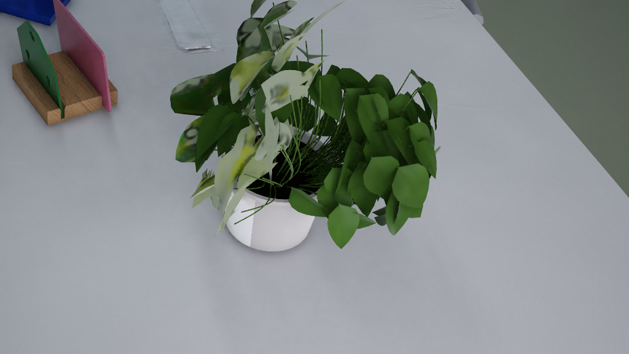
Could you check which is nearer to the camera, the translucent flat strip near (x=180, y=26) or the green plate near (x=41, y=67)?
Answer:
The green plate.
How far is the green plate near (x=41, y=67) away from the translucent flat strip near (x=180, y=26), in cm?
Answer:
Approx. 33 centimetres.
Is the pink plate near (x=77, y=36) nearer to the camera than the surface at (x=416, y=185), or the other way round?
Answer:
The surface at (x=416, y=185).
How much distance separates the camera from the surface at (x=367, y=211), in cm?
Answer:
Approx. 144 centimetres.
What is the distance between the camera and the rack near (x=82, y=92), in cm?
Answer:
Approx. 169 centimetres.
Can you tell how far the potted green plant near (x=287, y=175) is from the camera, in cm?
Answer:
Approx. 151 centimetres.
